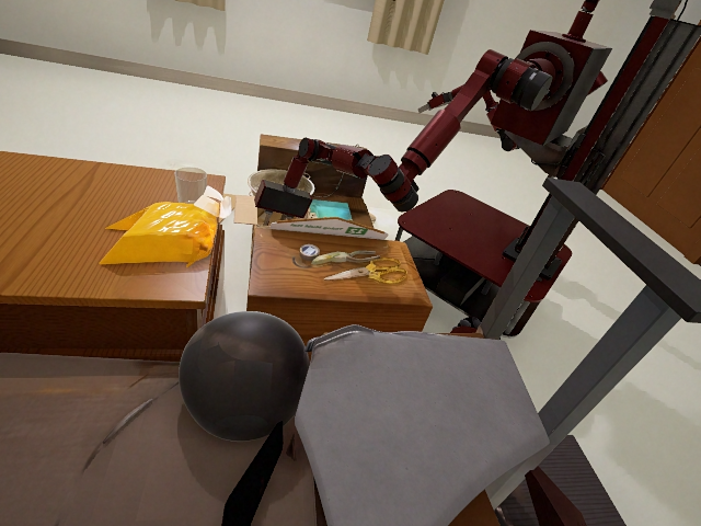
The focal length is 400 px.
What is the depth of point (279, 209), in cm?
122.1
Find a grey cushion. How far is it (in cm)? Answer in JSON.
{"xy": [445, 399], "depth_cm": 69.2}
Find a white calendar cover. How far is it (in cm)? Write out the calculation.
Location: (364, 231)
Edges: (278, 220), (381, 230)
Size in the image = sqrt((381 - 278)**2 + (230 - 220)**2) = 103 px
Physical size ~ 28.5 cm
Distance from the camera = focal length * physical size / size in the image = 400 * 28.5 / 103 = 110.7 cm
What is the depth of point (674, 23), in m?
1.017
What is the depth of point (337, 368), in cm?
68.7
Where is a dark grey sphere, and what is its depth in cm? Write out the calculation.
Location: (240, 380)
Edges: (184, 402), (282, 430)
Size in the image = sqrt((282 - 184)**2 + (430 - 402)**2) = 102 px
Physical size ~ 18.3 cm
Distance from the camera = focal length * physical size / size in the image = 400 * 18.3 / 102 = 71.8 cm
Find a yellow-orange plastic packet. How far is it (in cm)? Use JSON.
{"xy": [165, 236], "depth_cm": 89.2}
